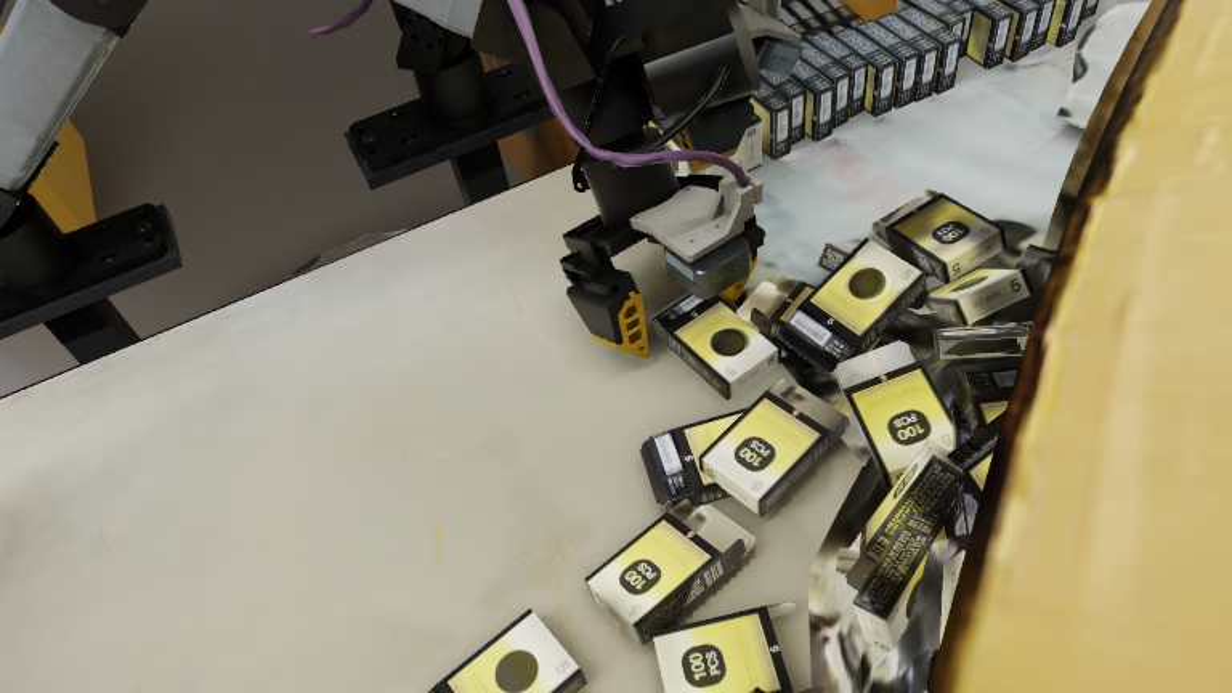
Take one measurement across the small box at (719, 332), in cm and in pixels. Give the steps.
Real span ≈ 5.1 cm
Endpoints: (689, 367), (737, 314)
Span in pixels = √((737 - 689)² + (367 - 314)²) = 72 px
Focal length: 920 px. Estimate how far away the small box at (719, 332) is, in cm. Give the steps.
Distance = focal length · real span / span in pixels = 920 · 5.1 / 72 = 65.2 cm
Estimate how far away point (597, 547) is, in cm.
57.3
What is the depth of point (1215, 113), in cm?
30.2
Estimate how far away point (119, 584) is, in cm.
59.9
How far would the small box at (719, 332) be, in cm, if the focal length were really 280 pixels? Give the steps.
Distance = focal length · real span / span in pixels = 280 · 5.1 / 72 = 19.8 cm
